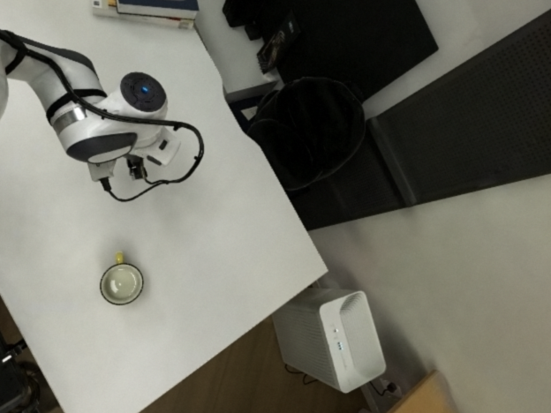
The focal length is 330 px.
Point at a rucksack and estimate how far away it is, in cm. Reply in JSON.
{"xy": [323, 131], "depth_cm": 103.5}
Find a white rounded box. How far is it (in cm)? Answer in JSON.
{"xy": [306, 330], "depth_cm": 141.5}
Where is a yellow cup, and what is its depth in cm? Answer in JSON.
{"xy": [127, 286], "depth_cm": 85.3}
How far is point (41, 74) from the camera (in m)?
0.48
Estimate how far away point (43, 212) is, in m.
0.83
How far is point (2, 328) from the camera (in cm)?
132.2
